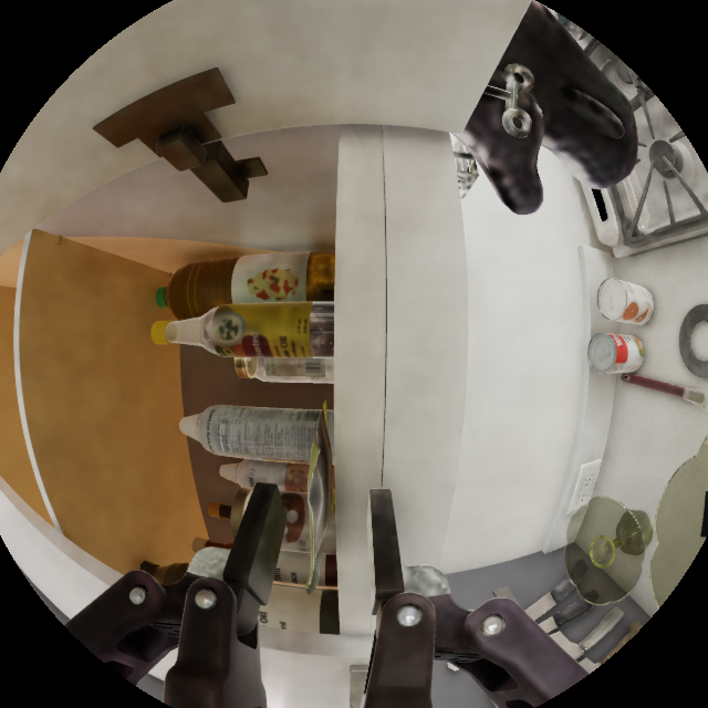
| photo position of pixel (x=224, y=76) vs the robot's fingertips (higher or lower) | higher |
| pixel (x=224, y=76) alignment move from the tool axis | left: 32 mm / up: 148 mm |
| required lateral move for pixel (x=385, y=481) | right |
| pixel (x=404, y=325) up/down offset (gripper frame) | up: 53 mm |
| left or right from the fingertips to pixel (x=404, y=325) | right |
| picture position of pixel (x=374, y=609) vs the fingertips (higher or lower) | lower |
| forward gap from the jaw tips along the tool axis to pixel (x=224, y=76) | 20 mm |
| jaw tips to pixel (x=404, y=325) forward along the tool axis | 34 mm |
